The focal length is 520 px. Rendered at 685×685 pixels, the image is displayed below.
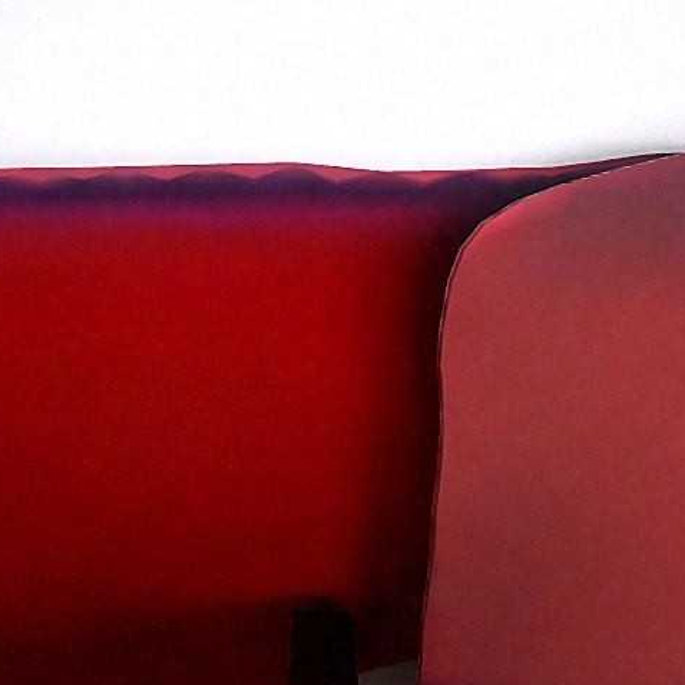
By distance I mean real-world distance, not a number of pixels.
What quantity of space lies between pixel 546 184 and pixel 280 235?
0.04 meters

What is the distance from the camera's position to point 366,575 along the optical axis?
9.8 centimetres

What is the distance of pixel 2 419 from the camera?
8.3 centimetres

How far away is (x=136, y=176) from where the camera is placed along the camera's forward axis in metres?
0.08

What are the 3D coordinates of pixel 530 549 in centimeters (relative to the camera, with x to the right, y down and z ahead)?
(2.8, 3.1, 7.8)

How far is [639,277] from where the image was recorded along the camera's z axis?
0.224 feet

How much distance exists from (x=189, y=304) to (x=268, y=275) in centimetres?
1.3

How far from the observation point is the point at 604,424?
0.07 m

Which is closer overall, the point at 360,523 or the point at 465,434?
the point at 465,434

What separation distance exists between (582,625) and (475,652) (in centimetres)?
1.8

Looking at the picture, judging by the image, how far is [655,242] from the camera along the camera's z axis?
0.221 ft

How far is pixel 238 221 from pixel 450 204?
3.1 centimetres

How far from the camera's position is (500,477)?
2.89 inches

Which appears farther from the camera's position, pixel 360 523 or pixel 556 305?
pixel 360 523

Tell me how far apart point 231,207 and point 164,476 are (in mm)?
47

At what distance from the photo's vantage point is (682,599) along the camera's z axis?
0.09 meters

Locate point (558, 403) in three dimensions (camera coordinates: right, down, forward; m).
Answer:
(0.028, 0.009, 0.072)

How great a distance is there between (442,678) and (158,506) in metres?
0.06

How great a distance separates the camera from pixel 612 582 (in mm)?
82

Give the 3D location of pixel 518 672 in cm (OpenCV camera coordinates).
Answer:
(2.9, 5.6, 8.4)
